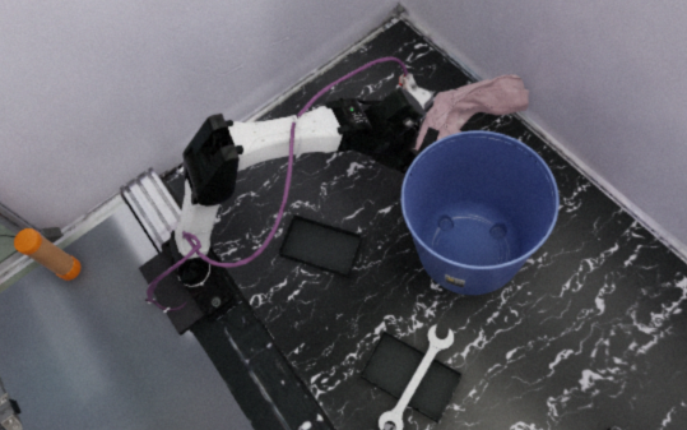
distance from camera to the brown orange cylinder at x=26, y=240 = 121 centimetres
d(the brown orange cylinder at x=26, y=240, the silver wrench at x=448, y=342) = 84 centimetres
the point at x=83, y=115 → the blue trash bin at x=470, y=243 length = 82 centimetres
the silver wrench at x=448, y=342 distance to camera = 120 centimetres
the black flat box at x=334, y=253 depth from viewpoint = 132 centimetres
Euclidean distance the black flat box at x=334, y=253 to the point at x=479, y=402 = 39 centimetres
depth at the blue trash bin at x=470, y=243 = 129 centimetres
the point at x=585, y=221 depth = 130 centimetres
